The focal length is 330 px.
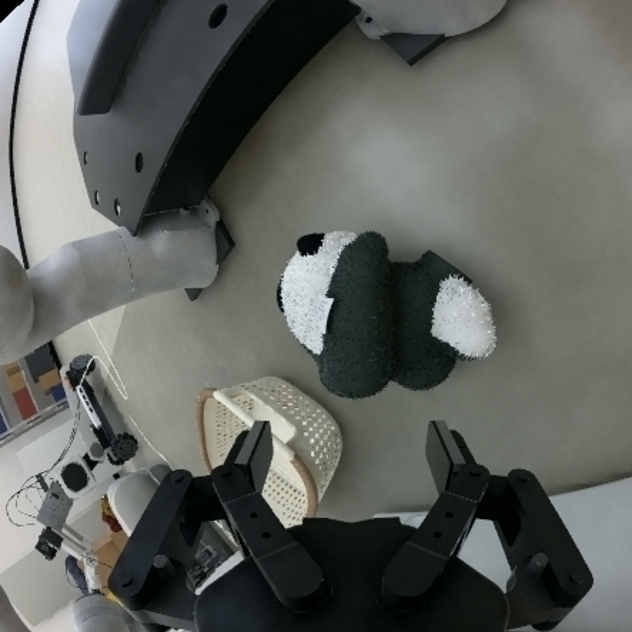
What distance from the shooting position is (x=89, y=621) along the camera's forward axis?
0.864ft

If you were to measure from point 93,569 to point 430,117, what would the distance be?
1992mm

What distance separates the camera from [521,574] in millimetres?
60

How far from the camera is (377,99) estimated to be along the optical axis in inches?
11.06

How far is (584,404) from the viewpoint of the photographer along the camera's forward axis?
9.32 inches

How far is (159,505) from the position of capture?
0.296ft

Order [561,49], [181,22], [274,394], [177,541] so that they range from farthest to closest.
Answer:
[274,394] > [181,22] > [561,49] > [177,541]

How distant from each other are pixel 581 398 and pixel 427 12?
38.1 cm

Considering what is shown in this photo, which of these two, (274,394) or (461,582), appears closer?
(461,582)

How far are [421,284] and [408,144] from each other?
0.149 metres

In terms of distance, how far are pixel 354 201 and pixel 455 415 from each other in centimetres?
26.1

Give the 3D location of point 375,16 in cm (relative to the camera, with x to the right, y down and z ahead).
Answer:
(4.4, -27.3, 20.8)

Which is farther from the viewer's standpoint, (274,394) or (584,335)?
(274,394)

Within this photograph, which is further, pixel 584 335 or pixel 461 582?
pixel 584 335

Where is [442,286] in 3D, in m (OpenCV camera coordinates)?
(0.097, -0.025, 0.240)

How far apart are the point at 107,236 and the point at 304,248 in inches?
11.95

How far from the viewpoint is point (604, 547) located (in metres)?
0.151

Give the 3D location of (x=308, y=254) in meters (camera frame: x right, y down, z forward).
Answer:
(-0.006, -0.049, 0.259)

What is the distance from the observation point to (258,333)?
500 mm

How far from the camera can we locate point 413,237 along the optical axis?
309 mm

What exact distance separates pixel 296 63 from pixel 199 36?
108mm

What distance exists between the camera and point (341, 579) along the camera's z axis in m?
0.065

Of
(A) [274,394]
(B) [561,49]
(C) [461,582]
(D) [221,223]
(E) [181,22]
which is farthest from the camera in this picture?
(D) [221,223]
